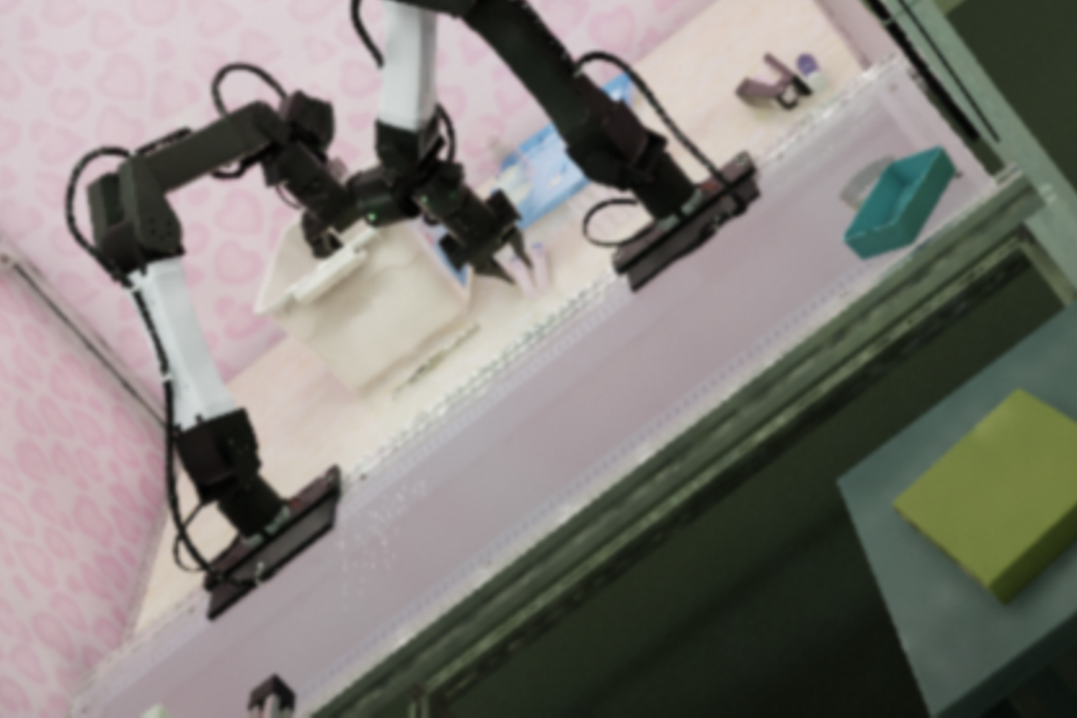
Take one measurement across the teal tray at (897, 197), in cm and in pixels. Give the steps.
Physical span ~ 13.6 cm
Edges: (864, 260), (937, 145)
Span in the image = sqrt((937 - 864)**2 + (260 - 145)**2) = 136 px
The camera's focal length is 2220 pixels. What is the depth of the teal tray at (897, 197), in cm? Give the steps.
Distance = focal length * physical span / span in the image = 2220 * 13.6 / 136 = 222.0 cm
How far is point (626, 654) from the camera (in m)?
3.54
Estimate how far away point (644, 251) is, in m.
2.51
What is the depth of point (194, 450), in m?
2.56
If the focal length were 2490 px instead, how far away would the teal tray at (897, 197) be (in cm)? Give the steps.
Distance = focal length * physical span / span in the image = 2490 * 13.6 / 136 = 249.0 cm
